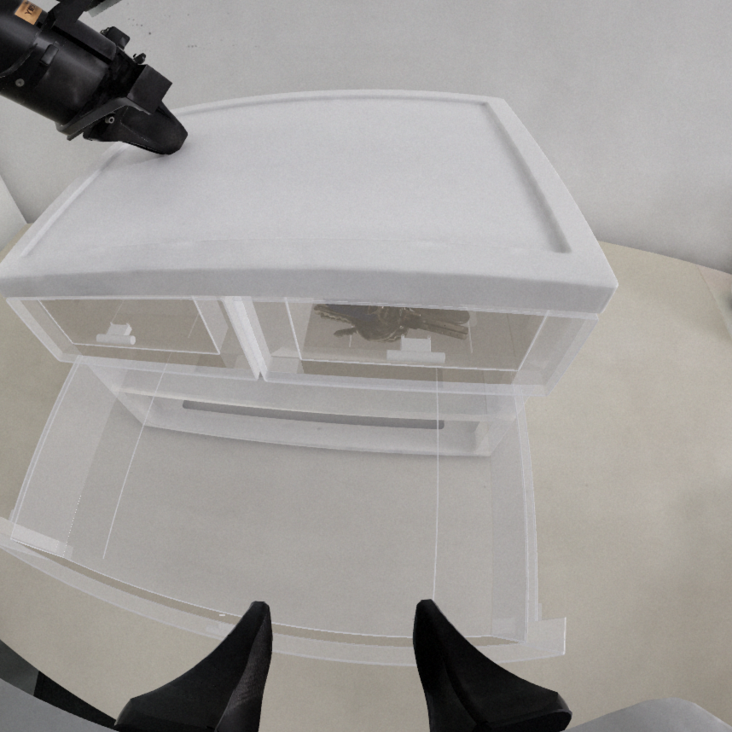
Prompt: For this image, determine the depth of the white drawer cabinet at <383, 303>. (Unit: cm) No need to be exact.
Response: Around 17 centimeters

Prompt: From the camera, how far is the spot at <508, 170> in cm? No need to be exact.
Response: Around 20 centimeters

Prompt: Okay, how far behind the spot at <343, 698> does the spot at <559, 404> sit in cm? No need to be exact.
Response: Around 15 centimeters

Prompt: Given the spot at <61, 53> and the spot at <659, 404>, return the one closer to the camera.
Response: The spot at <61, 53>

Prompt: Give me the range from the camera to the spot at <171, 246>. (Unit: cm) No need to be exact.
Response: Around 16 centimeters

Prompt: Say the depth of the spot at <325, 194>. (Unit: cm) No need to be exact.
Response: Around 19 centimeters

